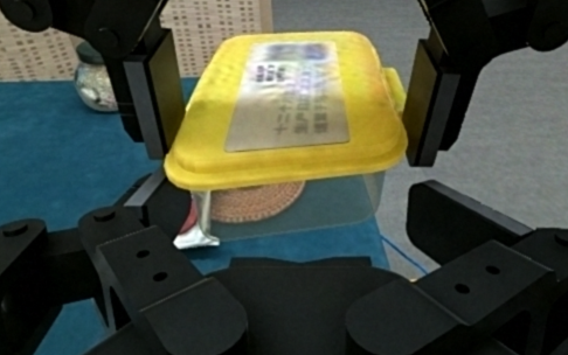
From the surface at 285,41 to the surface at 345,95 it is 4.9 cm.
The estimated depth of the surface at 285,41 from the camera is 16.9 cm.
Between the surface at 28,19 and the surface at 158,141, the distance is 4.5 cm.
